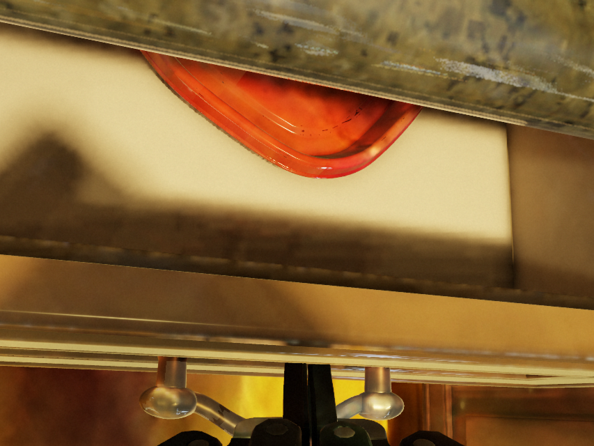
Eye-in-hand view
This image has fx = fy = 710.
d(the surface at [454, 339], the surface at [443, 237]) - 17.0 cm.
d(the surface at [16, 248], the surface at [56, 228]) - 11.0 cm.
d(the surface at [99, 70], the surface at [458, 412]) - 76.9 cm.
